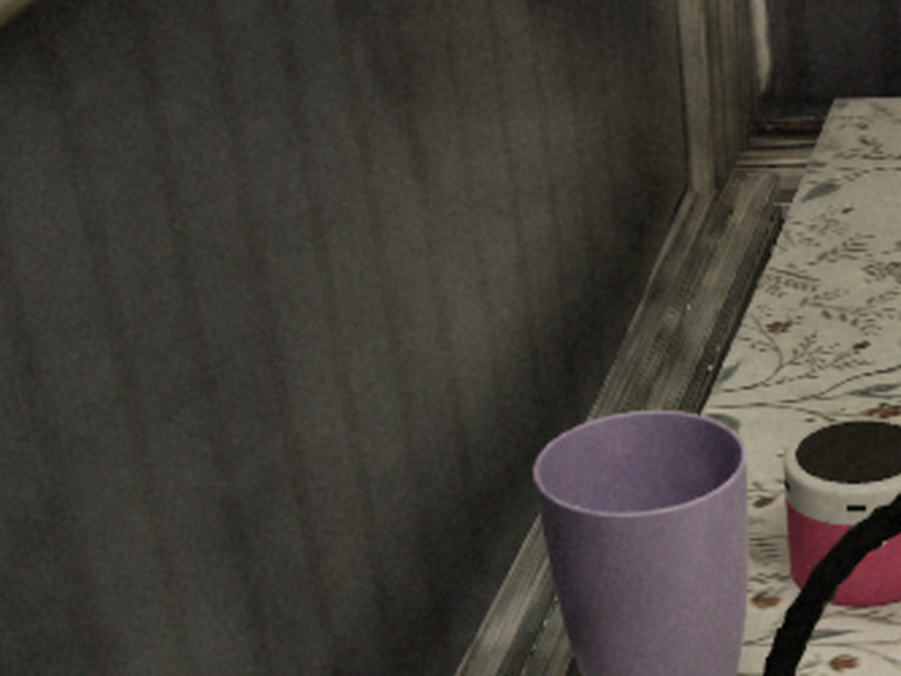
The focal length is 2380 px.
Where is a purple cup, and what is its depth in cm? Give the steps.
Location: (626, 585)
Endpoints: (552, 575), (749, 568)
Size in the image = √((749 - 552)² + (575 - 568)²) = 197 px
Physical size ≈ 7.2 cm
Distance from the camera = focal length × physical size / size in the image = 2380 × 7.2 / 197 = 87.0 cm
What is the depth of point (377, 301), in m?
0.94
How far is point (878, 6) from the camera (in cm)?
143.6
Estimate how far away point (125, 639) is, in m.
0.73
